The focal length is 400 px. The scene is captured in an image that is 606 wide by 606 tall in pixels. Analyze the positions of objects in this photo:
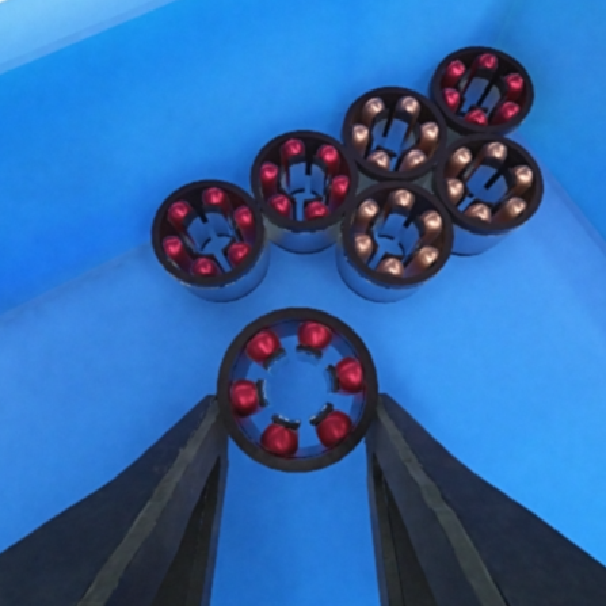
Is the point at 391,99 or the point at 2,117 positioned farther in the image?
the point at 391,99

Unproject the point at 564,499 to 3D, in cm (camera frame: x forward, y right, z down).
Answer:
(12.8, 8.4, 6.3)

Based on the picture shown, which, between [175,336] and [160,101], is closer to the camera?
[160,101]

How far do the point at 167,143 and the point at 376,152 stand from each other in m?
0.064

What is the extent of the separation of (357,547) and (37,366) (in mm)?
121

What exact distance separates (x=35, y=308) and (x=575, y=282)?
0.194 metres

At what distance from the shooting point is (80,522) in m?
0.050

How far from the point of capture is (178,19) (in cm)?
8.3

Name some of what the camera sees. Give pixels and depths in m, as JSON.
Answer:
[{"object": "black rimmed cylinder", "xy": [255, 343], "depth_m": 0.087}]

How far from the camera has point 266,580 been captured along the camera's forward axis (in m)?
0.123

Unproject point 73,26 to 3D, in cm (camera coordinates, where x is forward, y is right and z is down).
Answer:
(7.7, -4.5, -5.4)

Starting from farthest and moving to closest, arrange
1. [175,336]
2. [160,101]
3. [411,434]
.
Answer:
[175,336] → [160,101] → [411,434]

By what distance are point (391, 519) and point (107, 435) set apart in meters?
0.096

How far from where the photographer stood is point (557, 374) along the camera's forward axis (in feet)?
0.448

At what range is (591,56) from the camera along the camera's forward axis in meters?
0.118

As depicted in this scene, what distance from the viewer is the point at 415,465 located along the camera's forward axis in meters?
0.063

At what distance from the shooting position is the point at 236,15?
0.290 feet

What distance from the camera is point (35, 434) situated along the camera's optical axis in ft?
0.432
